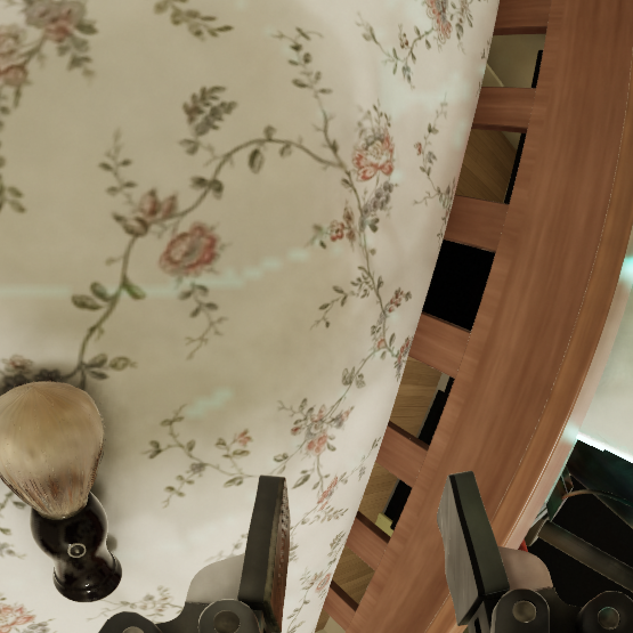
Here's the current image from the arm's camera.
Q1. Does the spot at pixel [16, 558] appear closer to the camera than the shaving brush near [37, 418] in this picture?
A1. No

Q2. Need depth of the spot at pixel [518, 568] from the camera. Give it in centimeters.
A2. 7.4 cm

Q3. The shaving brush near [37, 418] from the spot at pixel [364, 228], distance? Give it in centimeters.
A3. 17.8 cm

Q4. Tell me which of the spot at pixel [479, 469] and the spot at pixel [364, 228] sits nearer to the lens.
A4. The spot at pixel [364, 228]

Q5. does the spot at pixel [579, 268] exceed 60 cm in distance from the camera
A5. No

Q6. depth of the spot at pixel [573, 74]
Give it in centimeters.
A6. 23.7 cm

